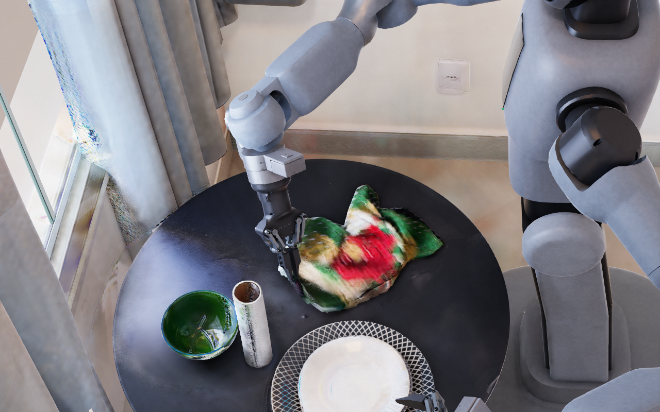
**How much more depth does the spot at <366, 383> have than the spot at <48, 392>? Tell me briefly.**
Just about 35 cm.

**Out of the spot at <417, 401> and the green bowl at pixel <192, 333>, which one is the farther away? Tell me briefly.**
That would be the green bowl at pixel <192, 333>.

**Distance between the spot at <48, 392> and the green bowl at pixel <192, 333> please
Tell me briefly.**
47 cm

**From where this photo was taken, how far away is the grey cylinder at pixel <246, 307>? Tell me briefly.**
I'd say 180 cm.

